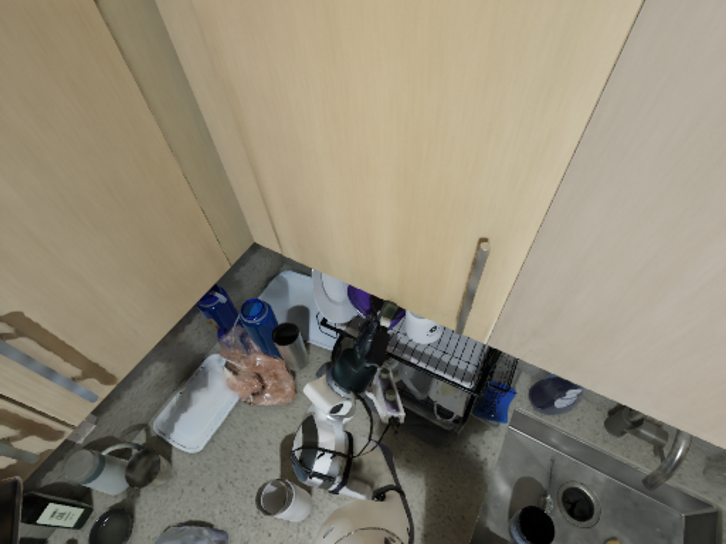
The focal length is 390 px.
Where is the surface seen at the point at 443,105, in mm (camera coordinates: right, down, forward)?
(75, -155, 361)

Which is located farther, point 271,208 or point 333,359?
point 333,359

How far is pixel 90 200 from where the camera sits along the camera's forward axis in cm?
47.2

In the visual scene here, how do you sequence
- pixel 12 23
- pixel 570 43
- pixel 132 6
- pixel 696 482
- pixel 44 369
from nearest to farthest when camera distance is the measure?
1. pixel 570 43
2. pixel 12 23
3. pixel 132 6
4. pixel 44 369
5. pixel 696 482

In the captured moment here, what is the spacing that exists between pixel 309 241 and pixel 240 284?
28.07 inches

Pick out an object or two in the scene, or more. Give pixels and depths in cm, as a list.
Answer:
- blue water bottle (260,320): 106.7 cm
- white tray (214,403): 117.4 cm
- sink faucet (664,472): 76.0 cm
- pink plastic bag (264,387): 116.2 cm
- white bottle (289,500): 87.1 cm

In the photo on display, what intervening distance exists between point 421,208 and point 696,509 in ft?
4.009

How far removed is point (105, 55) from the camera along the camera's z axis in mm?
426

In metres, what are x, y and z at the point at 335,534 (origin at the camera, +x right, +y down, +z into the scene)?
(-0.031, 0.291, 0.427)

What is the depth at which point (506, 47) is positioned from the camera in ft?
0.979

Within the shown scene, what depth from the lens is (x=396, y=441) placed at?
43.29 inches

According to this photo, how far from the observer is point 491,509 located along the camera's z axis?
44.07 inches

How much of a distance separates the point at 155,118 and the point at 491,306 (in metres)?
0.521

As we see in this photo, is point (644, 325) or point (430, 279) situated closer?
point (644, 325)

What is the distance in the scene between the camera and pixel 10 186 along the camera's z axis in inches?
15.61

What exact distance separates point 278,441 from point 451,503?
0.499m

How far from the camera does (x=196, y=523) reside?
39.49 inches

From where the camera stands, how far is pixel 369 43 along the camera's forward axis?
352 mm
